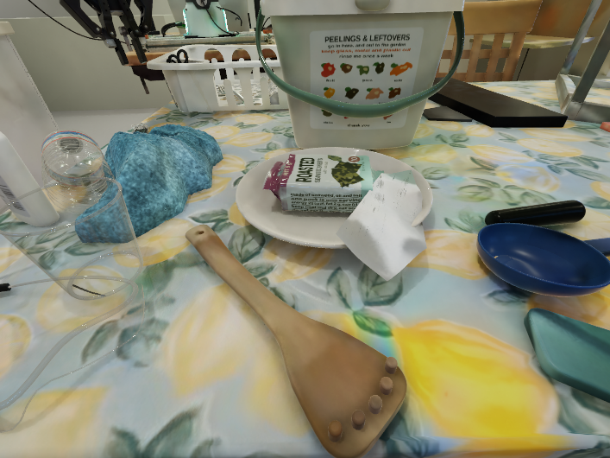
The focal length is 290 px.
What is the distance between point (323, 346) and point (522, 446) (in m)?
0.12

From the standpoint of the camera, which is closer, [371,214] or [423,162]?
[371,214]

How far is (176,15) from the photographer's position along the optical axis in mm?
1308

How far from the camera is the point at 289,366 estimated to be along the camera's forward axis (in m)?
0.18

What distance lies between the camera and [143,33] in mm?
516

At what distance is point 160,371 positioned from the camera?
0.20 meters

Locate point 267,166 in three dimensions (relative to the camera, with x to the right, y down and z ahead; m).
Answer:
(-0.049, -0.084, 0.387)

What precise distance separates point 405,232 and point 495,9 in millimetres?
1027

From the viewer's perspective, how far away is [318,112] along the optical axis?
434 mm

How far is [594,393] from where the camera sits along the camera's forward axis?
16.9 cm

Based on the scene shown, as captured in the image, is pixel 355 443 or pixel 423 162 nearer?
pixel 355 443

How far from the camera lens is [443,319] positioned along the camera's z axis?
8.58 inches

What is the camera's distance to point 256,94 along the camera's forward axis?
2.583ft

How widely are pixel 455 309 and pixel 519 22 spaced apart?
106.6cm

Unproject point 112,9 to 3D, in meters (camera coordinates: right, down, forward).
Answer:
(-0.315, -0.361, 0.478)

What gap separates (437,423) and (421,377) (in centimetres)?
2.6
